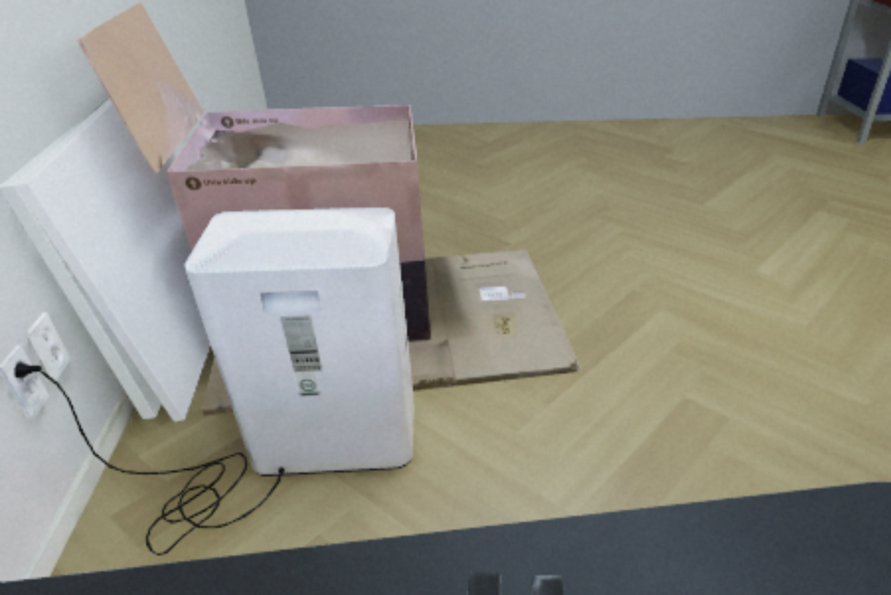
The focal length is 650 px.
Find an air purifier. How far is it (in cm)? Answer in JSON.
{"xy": [263, 275], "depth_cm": 110.4}
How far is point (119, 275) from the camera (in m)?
1.387
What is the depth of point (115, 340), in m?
1.415
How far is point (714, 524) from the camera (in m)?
0.372
